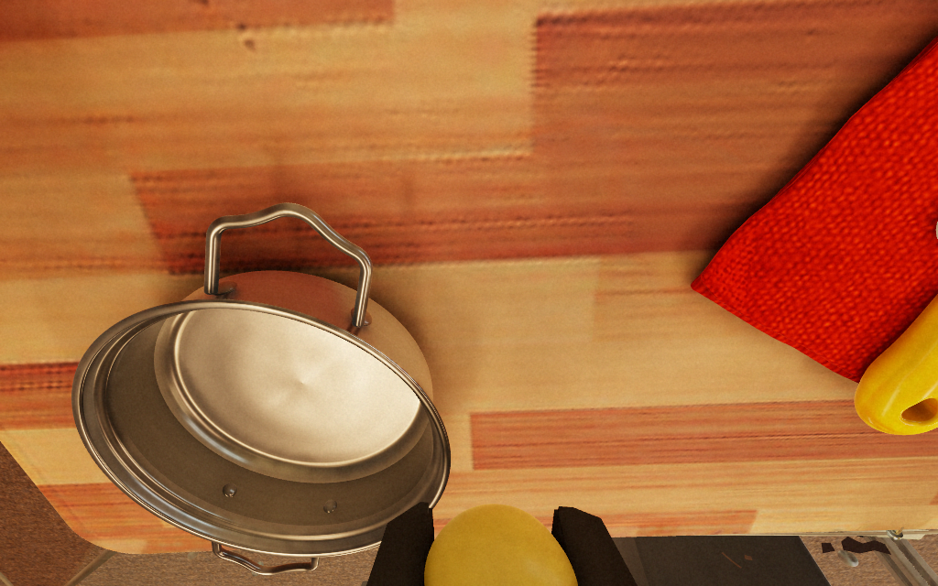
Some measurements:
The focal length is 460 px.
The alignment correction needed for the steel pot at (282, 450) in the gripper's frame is 7.4 cm to the left and 2.5 cm down.
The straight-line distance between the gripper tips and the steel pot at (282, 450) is 9.2 cm.
